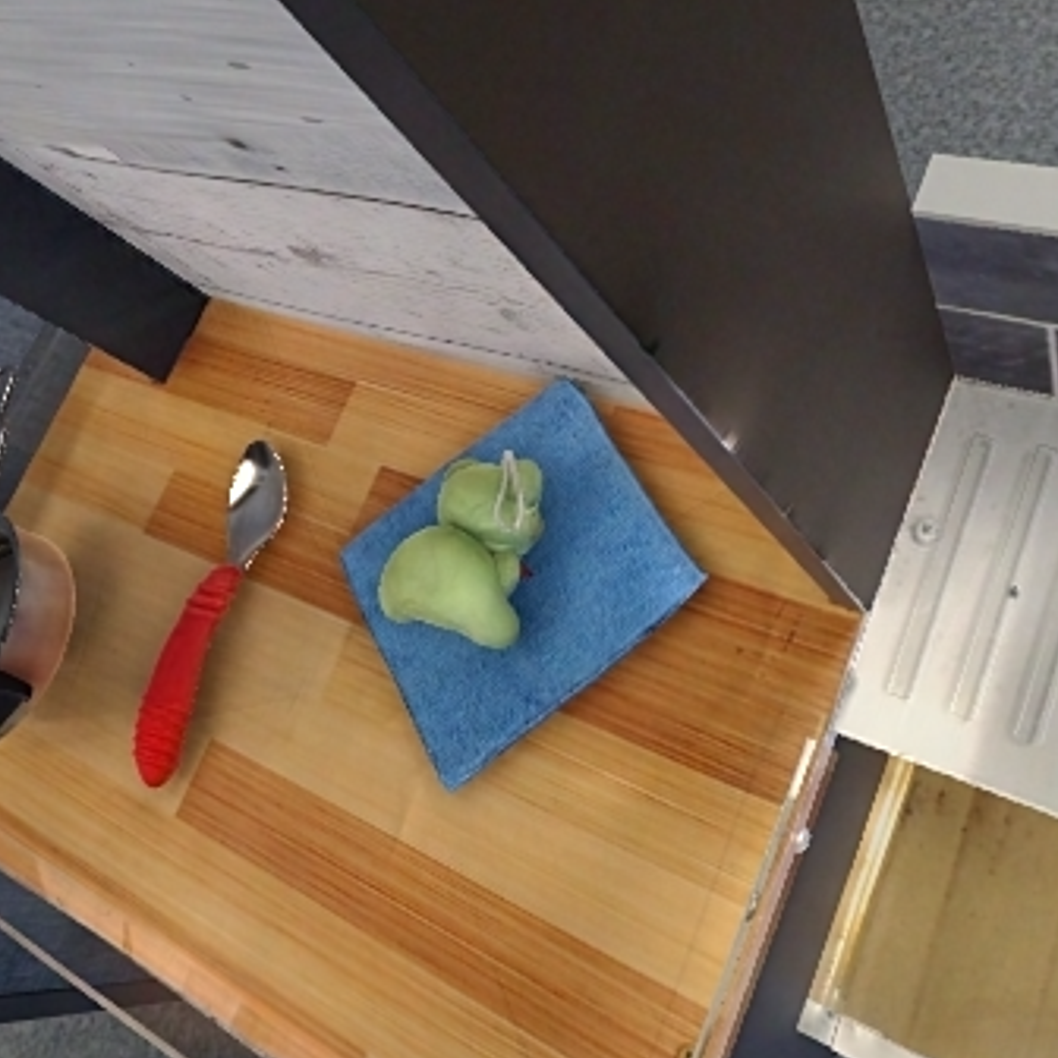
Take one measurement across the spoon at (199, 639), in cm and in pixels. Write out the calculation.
Physical size ≈ 13.4 cm
Endpoints: (141, 779), (277, 453)
Apparent size = sqrt((277 - 141)^2 + (779 - 453)^2) = 353 px
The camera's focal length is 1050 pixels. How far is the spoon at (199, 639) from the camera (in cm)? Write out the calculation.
Depth = focal length * physical size / apparent size = 1050 * 13.4 / 353 = 39.9 cm
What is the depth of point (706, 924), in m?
0.31
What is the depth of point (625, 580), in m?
0.35
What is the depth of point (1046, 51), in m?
1.06
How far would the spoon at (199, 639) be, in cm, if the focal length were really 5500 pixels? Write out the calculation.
Depth = focal length * physical size / apparent size = 5500 * 13.4 / 353 = 208.8 cm
